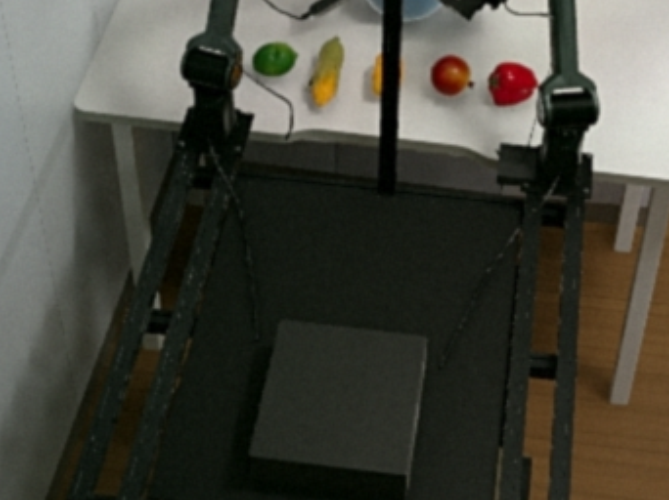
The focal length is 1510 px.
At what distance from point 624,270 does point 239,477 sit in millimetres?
1587

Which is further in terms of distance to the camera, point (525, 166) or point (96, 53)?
point (96, 53)

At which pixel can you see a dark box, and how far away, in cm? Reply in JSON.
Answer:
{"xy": [368, 407], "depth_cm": 223.1}

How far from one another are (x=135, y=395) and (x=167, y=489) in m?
1.107

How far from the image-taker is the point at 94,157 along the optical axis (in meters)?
3.049

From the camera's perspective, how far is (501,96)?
109.92 inches

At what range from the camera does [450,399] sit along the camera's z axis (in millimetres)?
2327

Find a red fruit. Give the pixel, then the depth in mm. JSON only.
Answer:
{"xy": [443, 73], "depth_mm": 2795}

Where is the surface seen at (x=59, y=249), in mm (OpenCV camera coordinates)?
(-525, -2, 2899)

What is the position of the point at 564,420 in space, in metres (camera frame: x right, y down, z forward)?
(0.347, 0.258, 2.275)

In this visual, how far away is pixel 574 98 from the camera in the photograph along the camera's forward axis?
8.228ft

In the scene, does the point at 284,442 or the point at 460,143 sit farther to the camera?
the point at 460,143

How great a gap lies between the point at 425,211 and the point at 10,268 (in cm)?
72.5

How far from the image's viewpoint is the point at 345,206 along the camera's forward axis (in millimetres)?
2613

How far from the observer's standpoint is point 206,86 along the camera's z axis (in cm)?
260.6

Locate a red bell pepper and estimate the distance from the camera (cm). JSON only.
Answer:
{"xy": [513, 88], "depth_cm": 278.2}

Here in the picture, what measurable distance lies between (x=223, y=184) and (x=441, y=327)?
474mm

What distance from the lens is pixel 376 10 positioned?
119.26 inches

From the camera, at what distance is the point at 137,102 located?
283.8cm
